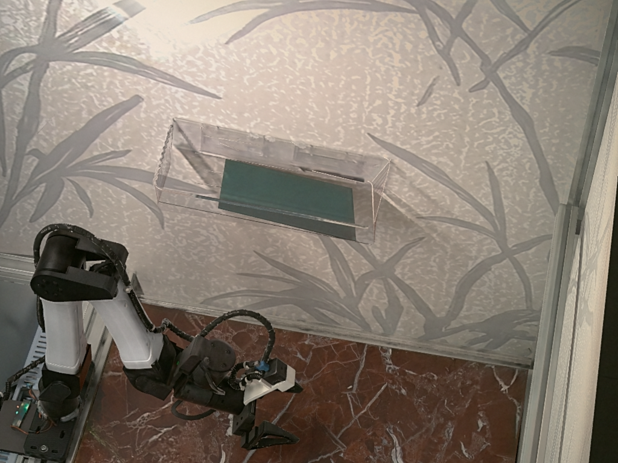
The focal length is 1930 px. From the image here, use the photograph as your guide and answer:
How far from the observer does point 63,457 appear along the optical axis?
3113mm

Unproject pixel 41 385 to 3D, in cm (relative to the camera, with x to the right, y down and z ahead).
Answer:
(-43.3, 25.0, 313.0)

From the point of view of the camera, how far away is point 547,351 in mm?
2822

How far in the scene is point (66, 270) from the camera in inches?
112.55

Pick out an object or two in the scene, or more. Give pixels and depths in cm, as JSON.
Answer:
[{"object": "clear plastic bin", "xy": [182, 179], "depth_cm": 312.1}]

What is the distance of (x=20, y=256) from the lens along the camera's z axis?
3.41 metres

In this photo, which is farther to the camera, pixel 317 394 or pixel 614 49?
pixel 317 394

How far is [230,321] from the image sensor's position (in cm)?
333.0

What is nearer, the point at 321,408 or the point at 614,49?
the point at 614,49

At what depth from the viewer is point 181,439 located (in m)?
3.17

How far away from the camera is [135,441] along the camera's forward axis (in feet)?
10.38

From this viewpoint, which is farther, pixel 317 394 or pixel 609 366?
pixel 609 366

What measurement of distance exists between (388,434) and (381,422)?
0.03 m

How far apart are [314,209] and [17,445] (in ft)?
2.03

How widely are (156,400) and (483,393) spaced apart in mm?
548

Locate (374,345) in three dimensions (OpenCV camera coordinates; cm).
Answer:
(11.2, 19.5, 330.7)

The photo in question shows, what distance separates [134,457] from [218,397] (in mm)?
205

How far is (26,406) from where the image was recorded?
10.437ft
